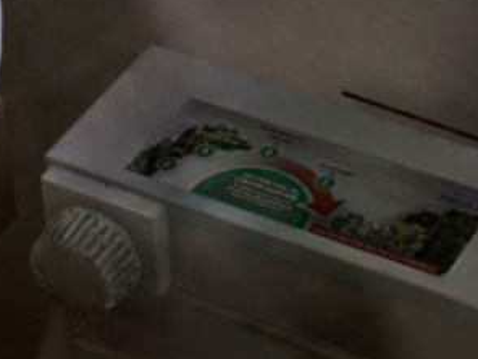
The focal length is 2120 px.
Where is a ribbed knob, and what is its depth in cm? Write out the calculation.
Location: (91, 283)
Endpoints: (47, 227), (120, 300)
Size in the image = sqrt((120 - 47)^2 + (300 - 227)^2) = 103 px
True size: about 5.9 cm
Depth = focal length * true size / size in the image = 2120 * 5.9 / 103 = 121.4 cm
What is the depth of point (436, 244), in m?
1.160
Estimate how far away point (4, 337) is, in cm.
158.8
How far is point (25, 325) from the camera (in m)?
1.565
